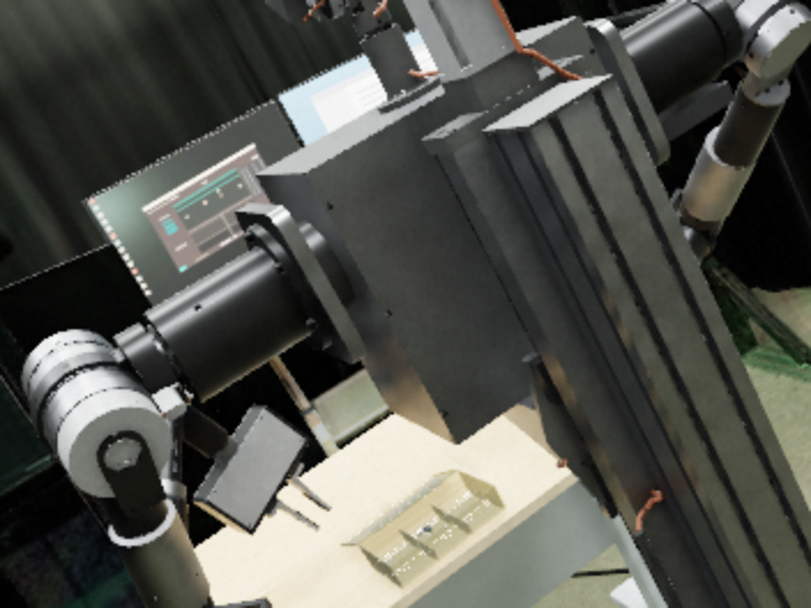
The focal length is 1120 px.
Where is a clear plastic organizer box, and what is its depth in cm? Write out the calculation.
Position in the image: (385, 535)
Edges: (371, 563), (479, 479)
Size in pixels = sqrt((479 - 371)**2 + (563 - 479)**2) = 137 px
True size ~ 19.1 cm
Depth = focal length * true size / size in pixels = 1120 * 19.1 / 137 = 156.1 cm
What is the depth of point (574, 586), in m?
2.434
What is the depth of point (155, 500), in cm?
93.3
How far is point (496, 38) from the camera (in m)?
0.866
